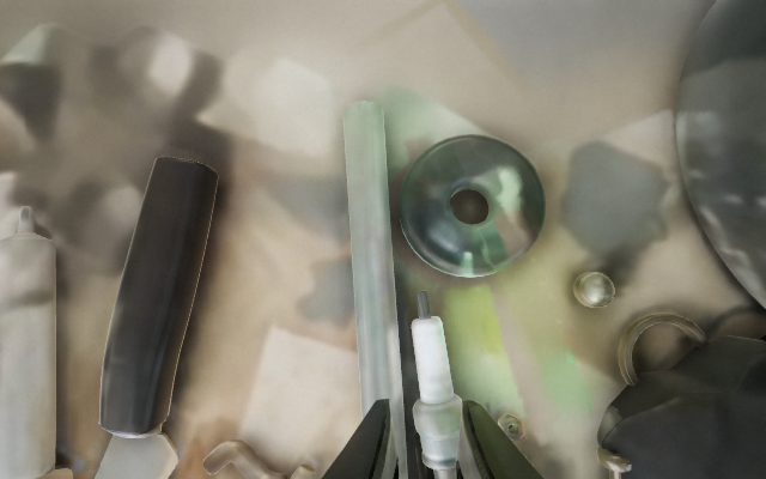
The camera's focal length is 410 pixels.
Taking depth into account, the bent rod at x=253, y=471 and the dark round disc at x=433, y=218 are 9.5 cm apart.
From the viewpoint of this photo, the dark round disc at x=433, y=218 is 12.4 cm away.
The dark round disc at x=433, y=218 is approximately 4.5 cm in width.
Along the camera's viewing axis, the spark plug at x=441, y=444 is 11.6 cm out.
